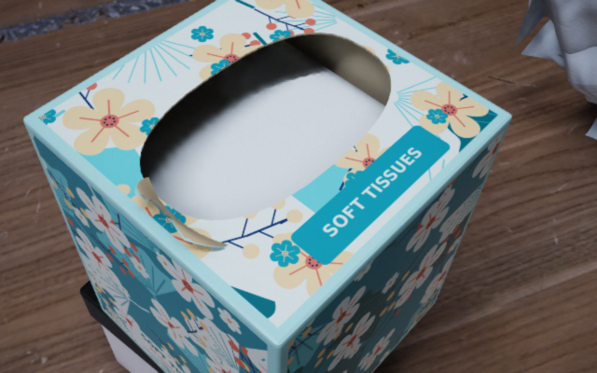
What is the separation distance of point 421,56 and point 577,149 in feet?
0.467

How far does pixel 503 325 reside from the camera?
0.411m

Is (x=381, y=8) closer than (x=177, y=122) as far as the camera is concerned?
No

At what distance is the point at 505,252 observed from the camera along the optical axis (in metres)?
0.443

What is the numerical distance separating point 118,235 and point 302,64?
4.00 inches

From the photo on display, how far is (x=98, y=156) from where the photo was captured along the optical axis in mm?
205

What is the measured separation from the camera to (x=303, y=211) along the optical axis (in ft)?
0.640

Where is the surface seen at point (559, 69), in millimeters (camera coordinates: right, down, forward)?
(210, -95, 551)

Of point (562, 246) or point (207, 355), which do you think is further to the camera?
point (562, 246)

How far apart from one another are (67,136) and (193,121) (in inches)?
2.02

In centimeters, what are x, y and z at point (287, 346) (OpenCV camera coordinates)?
(-0.3, 4.1, 17.5)

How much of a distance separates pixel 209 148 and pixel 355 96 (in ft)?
0.196

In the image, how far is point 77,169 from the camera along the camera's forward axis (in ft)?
0.663

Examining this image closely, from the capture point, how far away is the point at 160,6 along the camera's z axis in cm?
58.3

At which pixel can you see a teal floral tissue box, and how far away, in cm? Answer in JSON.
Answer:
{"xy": [227, 166], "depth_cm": 23.6}

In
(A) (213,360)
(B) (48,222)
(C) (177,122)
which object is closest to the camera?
(A) (213,360)

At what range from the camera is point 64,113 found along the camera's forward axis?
0.704 feet

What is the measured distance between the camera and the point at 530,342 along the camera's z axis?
40.5 cm
